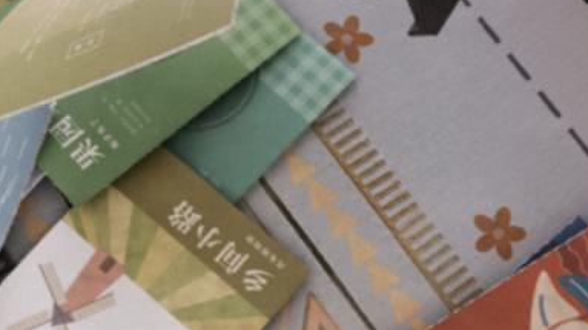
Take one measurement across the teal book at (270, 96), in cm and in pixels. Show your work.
Physical size ≈ 14.6 cm
Opposite edges: (197, 174), (320, 45)
Size in pixels = √((320 − 197)² + (174 − 45)²) = 178 px
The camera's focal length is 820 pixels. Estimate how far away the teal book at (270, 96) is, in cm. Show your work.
Distance = focal length × physical size ÷ size in pixels = 820 × 14.6 ÷ 178 = 67.3 cm
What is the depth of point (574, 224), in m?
0.644
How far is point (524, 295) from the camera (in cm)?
61.1
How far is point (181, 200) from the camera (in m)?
0.622
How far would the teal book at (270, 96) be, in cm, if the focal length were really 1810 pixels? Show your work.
Distance = focal length × physical size ÷ size in pixels = 1810 × 14.6 ÷ 178 = 148.5 cm
